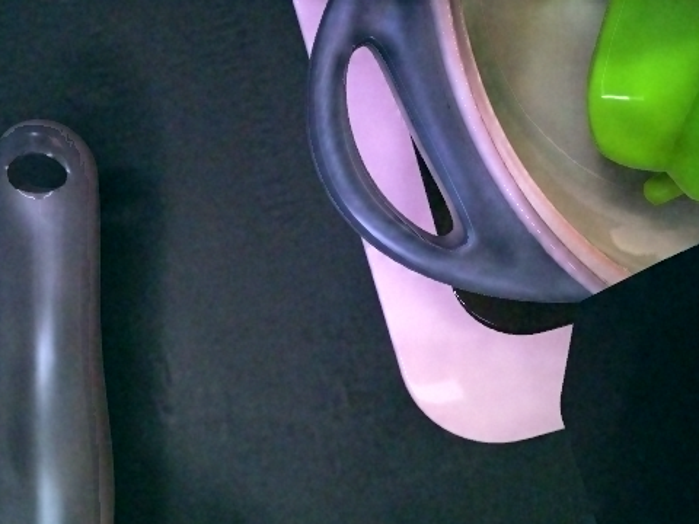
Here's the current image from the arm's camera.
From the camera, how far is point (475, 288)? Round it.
13 centimetres.
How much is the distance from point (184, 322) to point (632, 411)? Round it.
16 centimetres.
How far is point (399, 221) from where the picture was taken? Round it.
12 centimetres.
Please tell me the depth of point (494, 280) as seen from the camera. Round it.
13 centimetres.
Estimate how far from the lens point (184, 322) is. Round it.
21 centimetres.
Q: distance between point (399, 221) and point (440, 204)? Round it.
5 centimetres.
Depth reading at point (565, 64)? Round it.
17 centimetres.
